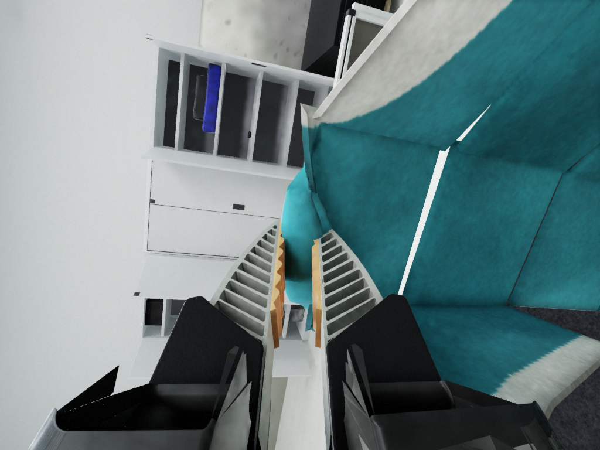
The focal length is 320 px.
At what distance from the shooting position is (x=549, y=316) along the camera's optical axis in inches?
18.22

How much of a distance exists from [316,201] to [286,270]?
24 millimetres

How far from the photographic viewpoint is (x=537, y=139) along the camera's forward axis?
0.14 meters

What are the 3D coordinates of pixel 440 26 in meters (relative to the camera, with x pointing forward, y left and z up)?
(0.089, -0.039, 0.055)

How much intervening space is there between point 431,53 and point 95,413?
0.11 meters

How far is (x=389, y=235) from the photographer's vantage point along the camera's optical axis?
139mm

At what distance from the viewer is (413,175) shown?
13.4cm

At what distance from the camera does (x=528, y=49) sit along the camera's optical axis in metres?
0.11

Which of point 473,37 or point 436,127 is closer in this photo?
point 473,37

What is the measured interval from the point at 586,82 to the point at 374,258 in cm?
10.6

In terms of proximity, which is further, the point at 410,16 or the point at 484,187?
the point at 484,187

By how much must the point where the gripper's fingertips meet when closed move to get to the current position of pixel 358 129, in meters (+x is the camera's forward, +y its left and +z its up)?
(0.004, -0.021, 0.041)

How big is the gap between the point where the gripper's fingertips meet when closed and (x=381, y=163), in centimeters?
4.7

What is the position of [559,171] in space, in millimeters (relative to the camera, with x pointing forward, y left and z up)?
(162, -132, 27)

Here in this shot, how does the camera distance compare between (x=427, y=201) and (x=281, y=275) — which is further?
(x=427, y=201)

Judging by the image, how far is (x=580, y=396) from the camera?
41.4 centimetres

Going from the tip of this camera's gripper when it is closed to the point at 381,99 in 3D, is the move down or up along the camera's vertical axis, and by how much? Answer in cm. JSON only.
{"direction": "up", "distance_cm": 4.8}

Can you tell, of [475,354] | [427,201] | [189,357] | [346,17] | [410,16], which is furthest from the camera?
[346,17]

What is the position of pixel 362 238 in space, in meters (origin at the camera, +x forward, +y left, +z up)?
(0.131, -0.026, -0.005)

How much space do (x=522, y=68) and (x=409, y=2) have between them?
0.06 m

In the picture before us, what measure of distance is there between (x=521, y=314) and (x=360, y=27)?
1.42m

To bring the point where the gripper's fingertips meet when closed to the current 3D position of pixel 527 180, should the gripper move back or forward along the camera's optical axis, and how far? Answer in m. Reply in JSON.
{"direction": "forward", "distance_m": 0.049}

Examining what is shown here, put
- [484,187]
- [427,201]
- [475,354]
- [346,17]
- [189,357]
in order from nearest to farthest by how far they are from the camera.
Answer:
1. [189,357]
2. [475,354]
3. [484,187]
4. [427,201]
5. [346,17]

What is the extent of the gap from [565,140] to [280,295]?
151 millimetres

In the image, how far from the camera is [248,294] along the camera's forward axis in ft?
0.27

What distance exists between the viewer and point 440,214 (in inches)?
5.80

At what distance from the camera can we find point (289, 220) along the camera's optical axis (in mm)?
96
